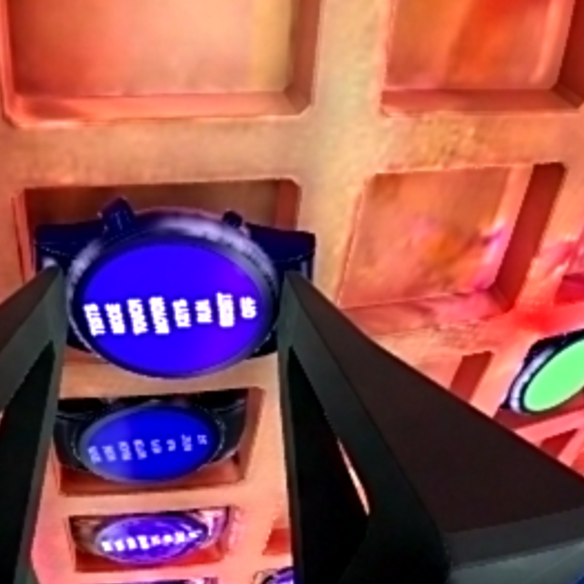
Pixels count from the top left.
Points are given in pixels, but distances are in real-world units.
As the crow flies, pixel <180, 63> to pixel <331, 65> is 3 cm.
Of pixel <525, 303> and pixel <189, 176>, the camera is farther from pixel <525, 303>.
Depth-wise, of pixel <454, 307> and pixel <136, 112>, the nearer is pixel <136, 112>.
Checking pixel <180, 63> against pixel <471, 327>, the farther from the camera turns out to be pixel <471, 327>.
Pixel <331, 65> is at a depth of 11 cm.
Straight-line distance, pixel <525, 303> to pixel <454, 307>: 2 cm.
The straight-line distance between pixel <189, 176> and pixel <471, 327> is 9 cm.
